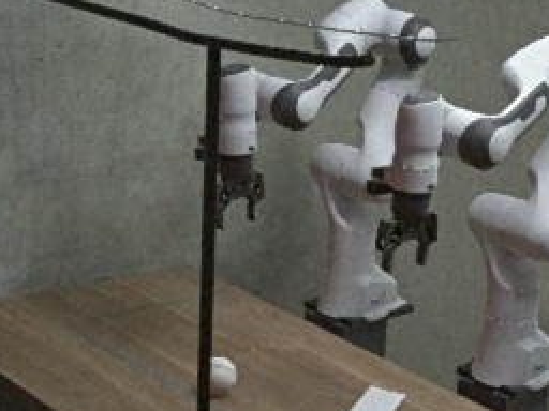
From where the camera stands, is pixel (297, 35) or pixel (492, 324) closer? Format: JSON Answer: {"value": "pixel (492, 324)"}
From where the camera stands, is pixel (423, 275) or pixel (86, 313) closer? Format: JSON Answer: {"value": "pixel (86, 313)"}
From where the camera stands, is pixel (275, 35) or pixel (455, 251) closer? Format: JSON Answer: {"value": "pixel (275, 35)"}
What distance is pixel (511, 61) from the camera at? Use metres. Format: JSON Answer: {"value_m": 2.8}
Could you work out the distance between pixel (511, 61) and pixel (455, 251)? Use metres. Format: JSON Answer: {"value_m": 1.6}
